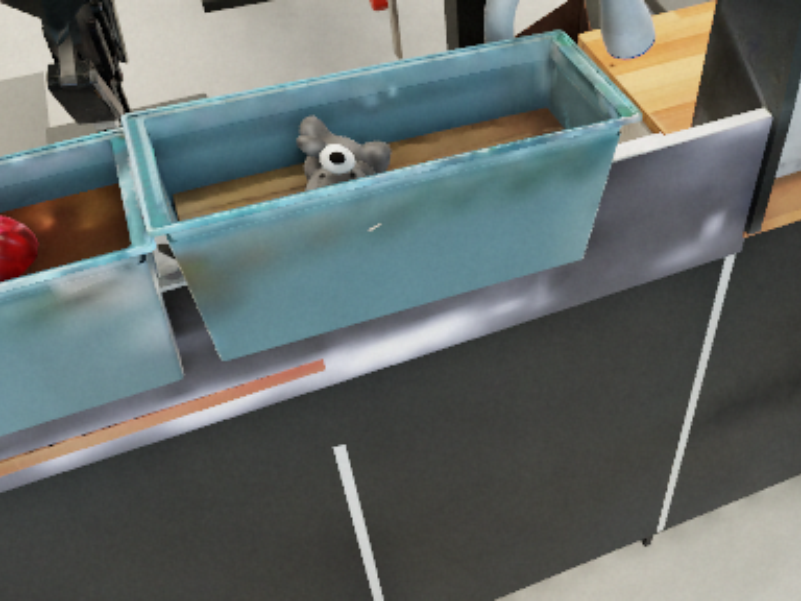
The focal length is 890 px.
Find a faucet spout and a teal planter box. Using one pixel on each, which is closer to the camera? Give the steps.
Faucet spout: at (639, 30), depth ≈ 59.1 cm
Teal planter box: at (474, 197), depth ≈ 49.5 cm
Compare the depths: 49.5 < 59.1
Answer: teal planter box
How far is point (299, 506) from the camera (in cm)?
72.4
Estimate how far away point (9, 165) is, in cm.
46.8
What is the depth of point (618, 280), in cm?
66.2
